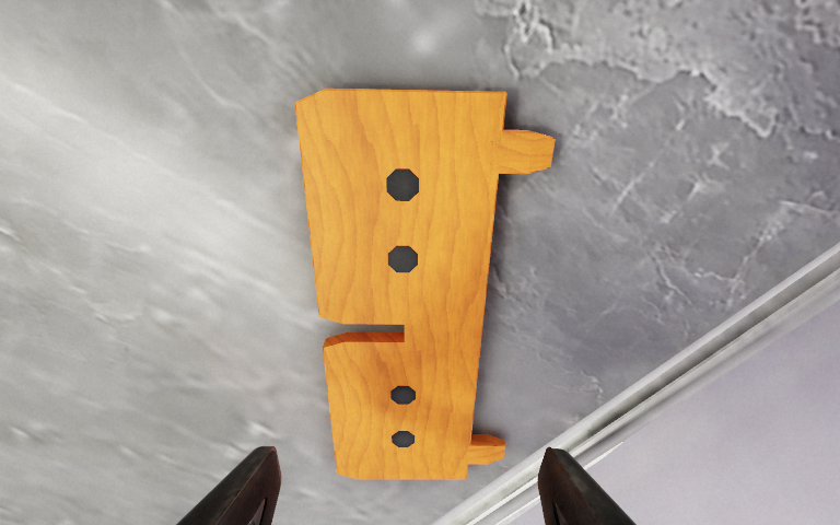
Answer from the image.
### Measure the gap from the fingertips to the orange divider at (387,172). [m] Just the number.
0.075

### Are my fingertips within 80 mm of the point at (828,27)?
No.

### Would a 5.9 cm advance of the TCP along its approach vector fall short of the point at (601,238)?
No.

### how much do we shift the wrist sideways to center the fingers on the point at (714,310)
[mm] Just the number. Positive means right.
93

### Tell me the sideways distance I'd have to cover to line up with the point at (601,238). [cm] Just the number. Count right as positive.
5.4

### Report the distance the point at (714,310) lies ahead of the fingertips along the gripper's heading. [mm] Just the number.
32

